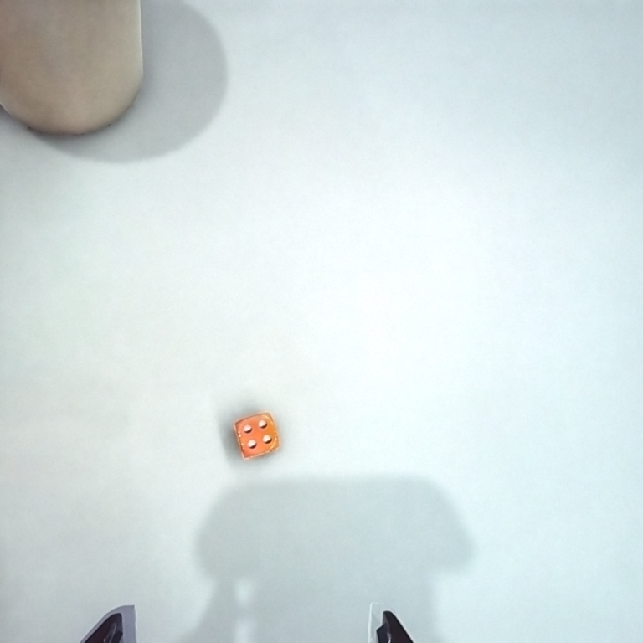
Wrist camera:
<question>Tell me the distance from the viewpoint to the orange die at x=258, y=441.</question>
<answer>7.0 inches.</answer>
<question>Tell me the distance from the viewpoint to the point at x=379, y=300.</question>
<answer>8.3 inches.</answer>
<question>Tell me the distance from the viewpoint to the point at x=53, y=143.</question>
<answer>8.1 inches.</answer>
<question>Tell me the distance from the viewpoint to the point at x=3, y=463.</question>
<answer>7.0 inches.</answer>
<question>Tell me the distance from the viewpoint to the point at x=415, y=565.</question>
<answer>7.4 inches.</answer>
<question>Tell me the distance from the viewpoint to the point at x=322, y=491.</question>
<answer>7.4 inches.</answer>
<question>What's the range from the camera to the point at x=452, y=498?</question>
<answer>7.7 inches.</answer>
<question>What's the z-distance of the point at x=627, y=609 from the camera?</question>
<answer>7.6 inches.</answer>
